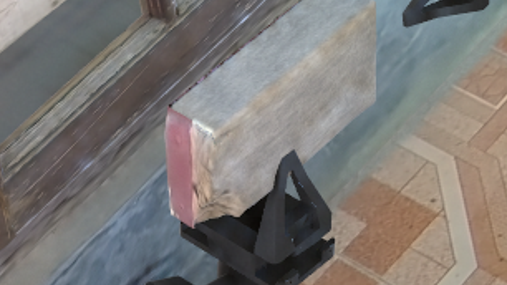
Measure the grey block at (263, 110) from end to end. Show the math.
True span: about 19.3 cm
Edge pixels: (169, 188), (375, 20)
Apparent span = sqrt((375 - 169)^2 + (188 - 20)^2) = 266 px
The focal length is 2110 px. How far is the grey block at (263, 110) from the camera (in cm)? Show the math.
Distance from the camera = focal length * true span / apparent span = 2110 * 19.3 / 266 = 153.1 cm
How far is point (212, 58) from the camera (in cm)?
184.2
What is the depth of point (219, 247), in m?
1.544
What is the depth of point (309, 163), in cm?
199.3
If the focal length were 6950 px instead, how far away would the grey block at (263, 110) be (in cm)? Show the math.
Distance from the camera = focal length * true span / apparent span = 6950 * 19.3 / 266 = 504.3 cm
